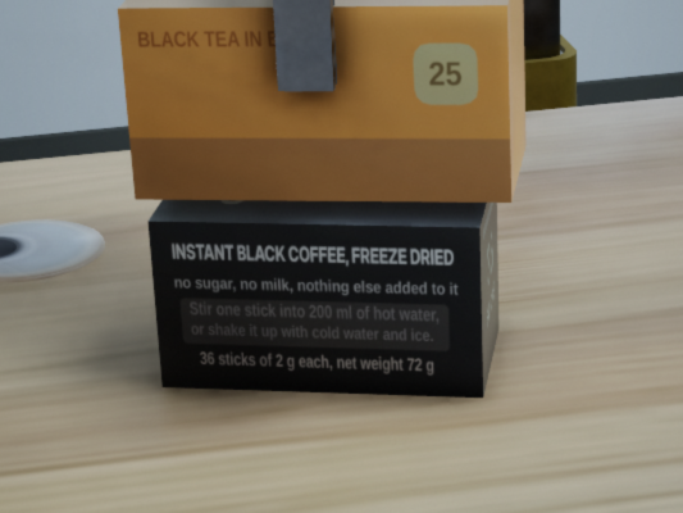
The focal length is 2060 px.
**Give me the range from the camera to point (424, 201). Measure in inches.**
It's roughly 32.5 inches from the lens.

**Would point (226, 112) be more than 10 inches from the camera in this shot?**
yes

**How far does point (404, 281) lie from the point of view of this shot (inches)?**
The camera is 31.9 inches from point (404, 281).

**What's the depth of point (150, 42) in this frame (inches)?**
Roughly 31.2 inches from the viewpoint.

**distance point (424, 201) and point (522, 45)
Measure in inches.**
Somewhere around 2.9 inches.

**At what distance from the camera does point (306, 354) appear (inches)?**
About 32.7 inches from the camera.

